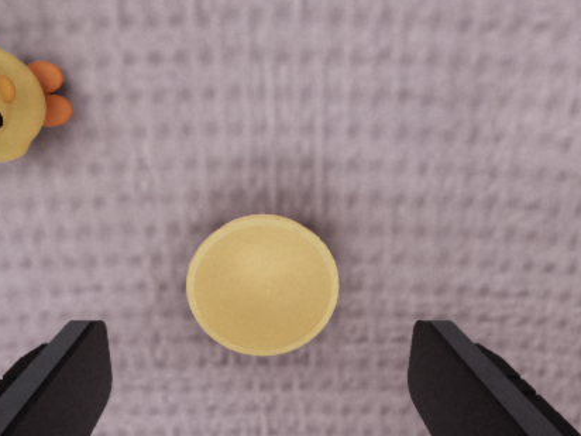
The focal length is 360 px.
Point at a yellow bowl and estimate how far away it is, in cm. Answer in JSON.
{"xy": [267, 277], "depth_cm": 13.4}
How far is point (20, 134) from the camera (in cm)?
10.4
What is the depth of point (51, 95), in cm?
11.5
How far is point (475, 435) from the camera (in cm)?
6.3
